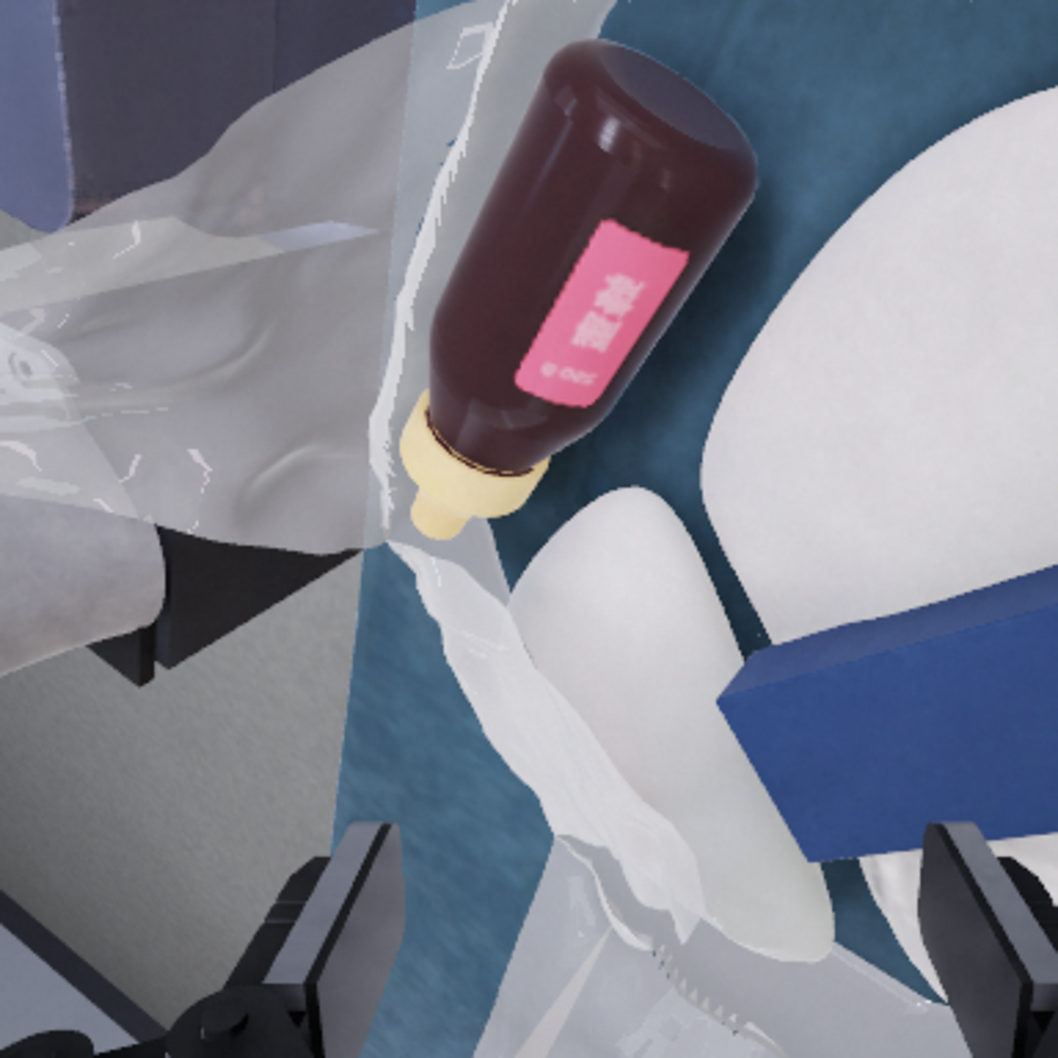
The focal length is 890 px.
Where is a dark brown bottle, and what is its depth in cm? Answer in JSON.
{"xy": [657, 166], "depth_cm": 18.6}
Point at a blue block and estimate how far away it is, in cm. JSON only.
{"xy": [1009, 723], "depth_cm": 18.8}
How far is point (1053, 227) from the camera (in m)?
0.175
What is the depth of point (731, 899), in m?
0.273
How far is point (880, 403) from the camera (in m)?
0.203
